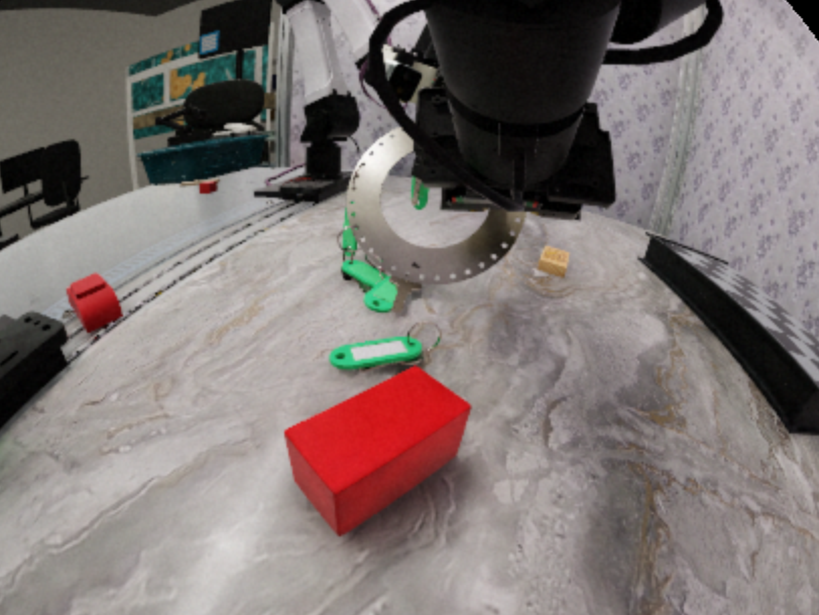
Report the longest visible dimension of the red block near [343, 468]. Answer in inches.
=> 2.5
